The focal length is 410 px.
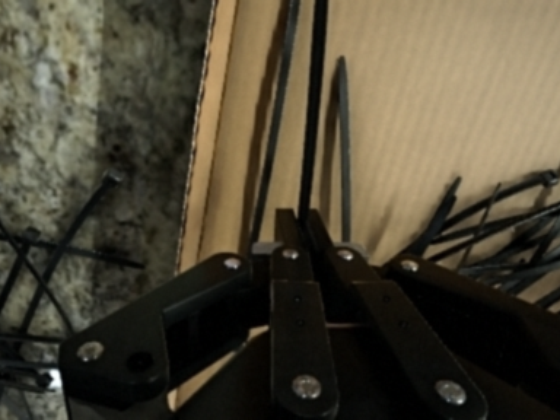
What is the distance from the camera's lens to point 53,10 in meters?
0.170

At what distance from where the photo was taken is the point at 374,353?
3.70 inches

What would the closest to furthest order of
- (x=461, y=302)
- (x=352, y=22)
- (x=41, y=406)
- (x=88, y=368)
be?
(x=88, y=368) → (x=461, y=302) → (x=352, y=22) → (x=41, y=406)

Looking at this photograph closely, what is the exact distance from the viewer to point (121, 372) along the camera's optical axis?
80mm

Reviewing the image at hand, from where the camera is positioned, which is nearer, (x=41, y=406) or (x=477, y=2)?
(x=477, y=2)

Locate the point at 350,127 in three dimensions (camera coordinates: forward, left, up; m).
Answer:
(0.202, -0.033, 0.039)

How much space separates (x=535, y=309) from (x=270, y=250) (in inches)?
2.93

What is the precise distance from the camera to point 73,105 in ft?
0.611

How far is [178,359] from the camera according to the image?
112 millimetres

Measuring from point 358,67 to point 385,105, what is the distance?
0.023 meters

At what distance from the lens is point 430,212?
0.225 metres

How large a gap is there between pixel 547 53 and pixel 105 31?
19.8 cm

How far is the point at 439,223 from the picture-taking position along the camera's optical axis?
7.72 inches

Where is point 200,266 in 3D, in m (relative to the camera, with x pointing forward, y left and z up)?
(0.119, 0.023, -0.016)

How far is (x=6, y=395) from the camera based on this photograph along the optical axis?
0.242m

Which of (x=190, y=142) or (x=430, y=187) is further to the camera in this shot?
(x=430, y=187)

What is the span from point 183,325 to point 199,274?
14 millimetres
